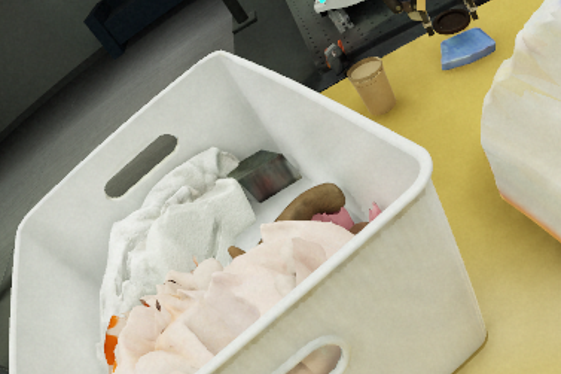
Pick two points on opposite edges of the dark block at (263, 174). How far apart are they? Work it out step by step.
Actual size ~ 5.1 cm
Opposite edges: (251, 155), (275, 194)
Size in pixels = sqrt((275 - 251)**2 + (194 - 155)**2) = 46 px
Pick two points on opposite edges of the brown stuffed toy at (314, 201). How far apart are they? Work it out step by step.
Actual size ~ 5.6 cm
Opposite edges: (279, 213), (343, 192)
Size in pixels = sqrt((343 - 279)**2 + (213 - 192)**2) = 67 px
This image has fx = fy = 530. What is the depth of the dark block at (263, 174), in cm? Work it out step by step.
Depth = focal length * actual size / size in pixels = 530 * 5.1 / 46 = 58.8 cm
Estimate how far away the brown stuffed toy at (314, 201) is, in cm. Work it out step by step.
Depth = focal length * actual size / size in pixels = 530 * 5.6 / 67 = 44.3 cm
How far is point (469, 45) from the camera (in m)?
0.575
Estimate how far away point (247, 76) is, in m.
0.467
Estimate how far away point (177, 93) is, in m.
0.523
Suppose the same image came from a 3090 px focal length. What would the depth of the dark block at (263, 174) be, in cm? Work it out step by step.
Depth = focal length * actual size / size in pixels = 3090 * 5.1 / 46 = 342.6 cm
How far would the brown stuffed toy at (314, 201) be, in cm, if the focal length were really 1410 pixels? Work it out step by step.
Depth = focal length * actual size / size in pixels = 1410 * 5.6 / 67 = 117.9 cm
